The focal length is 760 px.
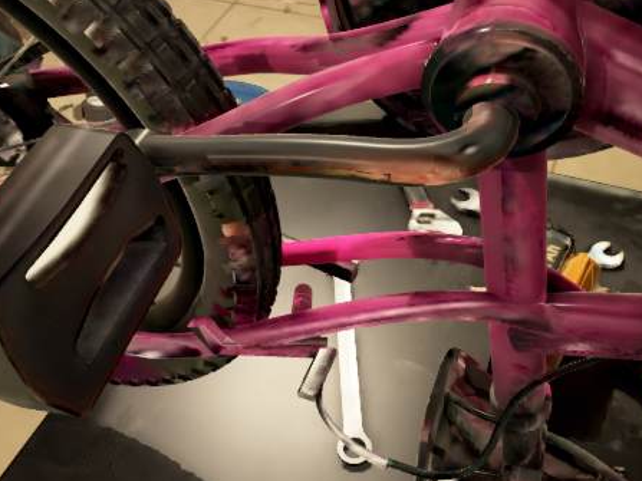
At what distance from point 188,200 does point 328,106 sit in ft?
0.347

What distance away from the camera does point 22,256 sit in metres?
0.205

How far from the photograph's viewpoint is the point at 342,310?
0.399 m

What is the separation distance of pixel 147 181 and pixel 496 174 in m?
0.146

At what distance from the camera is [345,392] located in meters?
0.613

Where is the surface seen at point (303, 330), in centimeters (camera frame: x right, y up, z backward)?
(-0.9, -4.8, -41.1)

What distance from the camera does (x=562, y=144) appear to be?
364 mm

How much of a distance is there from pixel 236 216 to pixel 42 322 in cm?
16.2

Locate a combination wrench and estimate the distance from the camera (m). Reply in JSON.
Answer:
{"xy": [349, 401], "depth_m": 0.608}

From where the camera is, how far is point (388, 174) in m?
0.243

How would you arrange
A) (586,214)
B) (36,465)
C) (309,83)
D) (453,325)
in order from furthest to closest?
1. (586,214)
2. (453,325)
3. (36,465)
4. (309,83)

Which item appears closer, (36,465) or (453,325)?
(36,465)

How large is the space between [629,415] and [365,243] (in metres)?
0.296

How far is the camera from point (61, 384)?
0.224 metres

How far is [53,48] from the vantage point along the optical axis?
13.06 inches

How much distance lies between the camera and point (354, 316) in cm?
39.5

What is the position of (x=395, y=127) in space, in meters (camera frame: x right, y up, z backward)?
(0.037, 0.056, -0.378)

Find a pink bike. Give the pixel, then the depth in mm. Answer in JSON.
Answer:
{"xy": [68, 241], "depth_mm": 229}

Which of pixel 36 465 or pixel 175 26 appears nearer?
pixel 175 26
